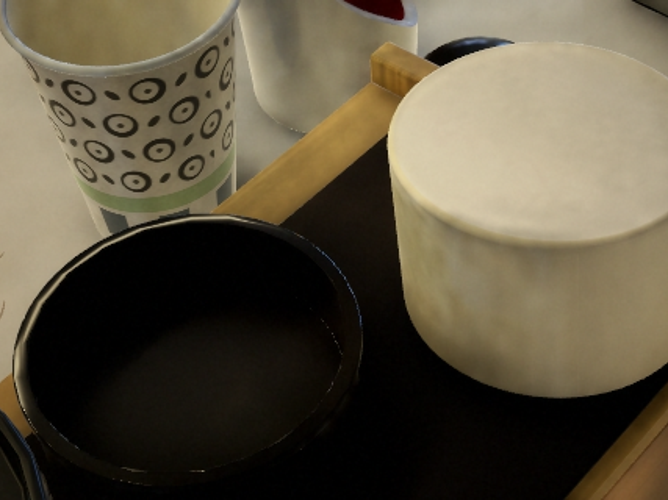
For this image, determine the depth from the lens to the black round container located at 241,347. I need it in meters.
about 0.330 meters
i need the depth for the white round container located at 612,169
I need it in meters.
about 0.297 meters
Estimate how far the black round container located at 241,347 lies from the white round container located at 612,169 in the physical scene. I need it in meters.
about 0.089 meters
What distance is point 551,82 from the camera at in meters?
about 0.317 meters
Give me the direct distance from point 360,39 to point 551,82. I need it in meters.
about 0.302 meters
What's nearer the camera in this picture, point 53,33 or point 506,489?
point 506,489
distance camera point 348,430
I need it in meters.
about 0.314 meters
